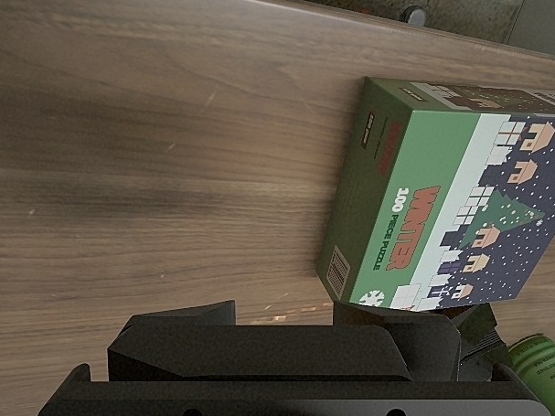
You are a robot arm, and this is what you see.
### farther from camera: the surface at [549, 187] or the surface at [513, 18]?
the surface at [513, 18]

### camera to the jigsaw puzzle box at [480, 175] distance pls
25.8 centimetres

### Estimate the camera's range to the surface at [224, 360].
10.1 centimetres

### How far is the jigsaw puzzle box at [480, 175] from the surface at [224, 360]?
21.4 centimetres

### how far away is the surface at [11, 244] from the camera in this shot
25.6 centimetres

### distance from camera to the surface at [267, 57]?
23.7 centimetres

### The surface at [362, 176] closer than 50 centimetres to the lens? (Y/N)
Y

